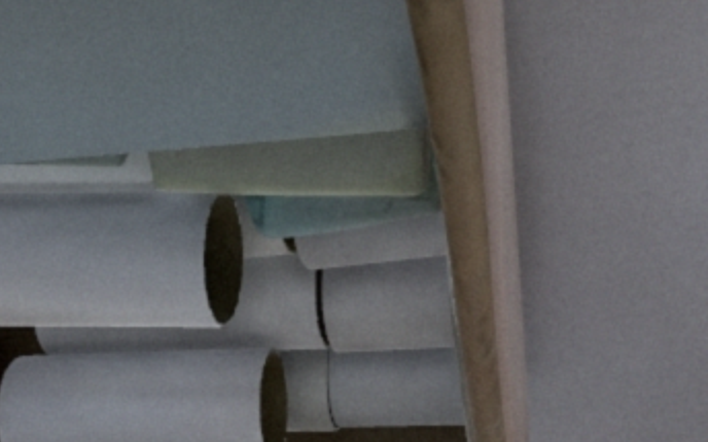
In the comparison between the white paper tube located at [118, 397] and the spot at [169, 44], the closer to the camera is the spot at [169, 44].
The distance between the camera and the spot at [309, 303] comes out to forty-five centimetres.
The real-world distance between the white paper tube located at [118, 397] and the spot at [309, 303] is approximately eight centimetres.
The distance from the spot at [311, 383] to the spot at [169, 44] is twenty-two centimetres.
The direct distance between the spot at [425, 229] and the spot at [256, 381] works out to eight centimetres.
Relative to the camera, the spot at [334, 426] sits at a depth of fifty centimetres.
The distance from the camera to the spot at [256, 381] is forty-five centimetres.
